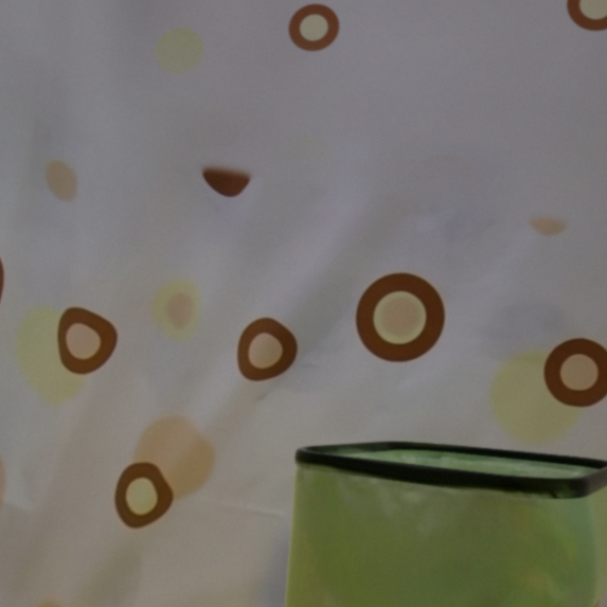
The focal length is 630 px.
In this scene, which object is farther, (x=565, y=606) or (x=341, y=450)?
(x=341, y=450)

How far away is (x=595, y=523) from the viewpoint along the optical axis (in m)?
0.387

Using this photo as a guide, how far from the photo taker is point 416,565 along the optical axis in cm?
39.4

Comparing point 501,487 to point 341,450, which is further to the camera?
point 341,450

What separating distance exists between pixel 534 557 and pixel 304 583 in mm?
173

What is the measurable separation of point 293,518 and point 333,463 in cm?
6.3

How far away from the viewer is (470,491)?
0.382m

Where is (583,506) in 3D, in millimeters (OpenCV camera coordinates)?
(177, 130, 374)

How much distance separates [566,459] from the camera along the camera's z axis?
550 millimetres

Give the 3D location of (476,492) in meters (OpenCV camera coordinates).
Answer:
(0.109, 0.121, 0.380)

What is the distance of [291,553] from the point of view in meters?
0.463

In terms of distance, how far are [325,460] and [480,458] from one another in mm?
215

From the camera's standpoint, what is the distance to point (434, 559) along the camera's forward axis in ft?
1.272

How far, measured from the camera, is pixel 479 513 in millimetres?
376

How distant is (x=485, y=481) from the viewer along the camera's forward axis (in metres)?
0.377

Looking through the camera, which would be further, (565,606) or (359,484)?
(359,484)

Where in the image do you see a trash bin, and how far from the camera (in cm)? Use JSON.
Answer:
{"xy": [475, 596], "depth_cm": 37.0}

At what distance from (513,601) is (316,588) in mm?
146
